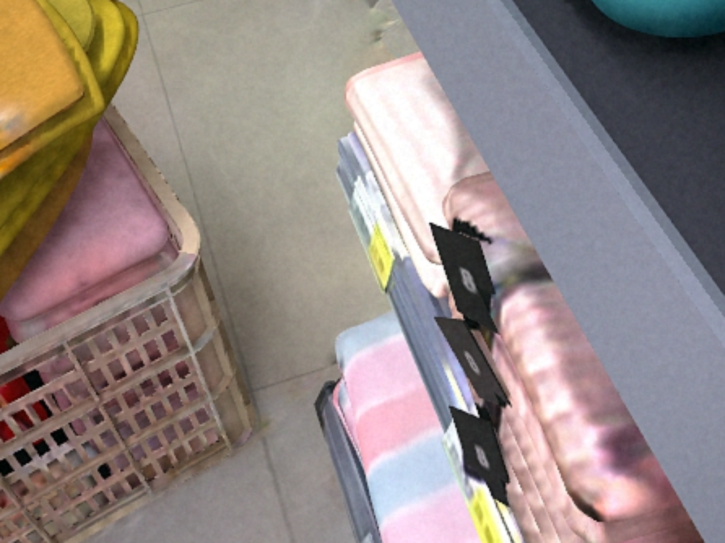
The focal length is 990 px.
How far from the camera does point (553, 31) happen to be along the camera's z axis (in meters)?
0.28

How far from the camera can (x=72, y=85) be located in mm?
738

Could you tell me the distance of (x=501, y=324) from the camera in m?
0.44

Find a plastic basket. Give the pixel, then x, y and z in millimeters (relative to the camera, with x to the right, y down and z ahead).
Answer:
(204, 334), at (-155, 61, 979)

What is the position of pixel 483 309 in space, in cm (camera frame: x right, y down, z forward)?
(5.7, 1.8, 46.1)

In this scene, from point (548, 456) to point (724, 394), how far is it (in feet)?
0.75

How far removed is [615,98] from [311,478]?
2.894 ft

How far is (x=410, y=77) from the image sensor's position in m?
0.65

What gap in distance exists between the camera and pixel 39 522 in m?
1.03

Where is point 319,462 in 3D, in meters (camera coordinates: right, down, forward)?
(-0.047, 0.212, 1.099)

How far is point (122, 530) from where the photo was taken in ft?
3.52

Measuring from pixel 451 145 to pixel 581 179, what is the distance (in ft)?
1.20

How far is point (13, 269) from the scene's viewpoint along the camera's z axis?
0.83 meters

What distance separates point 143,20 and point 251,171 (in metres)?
0.43

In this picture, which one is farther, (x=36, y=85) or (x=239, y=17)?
(x=239, y=17)

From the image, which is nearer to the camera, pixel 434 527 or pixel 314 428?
pixel 434 527

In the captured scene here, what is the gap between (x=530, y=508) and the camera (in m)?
0.47

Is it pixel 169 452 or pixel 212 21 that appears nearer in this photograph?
pixel 169 452
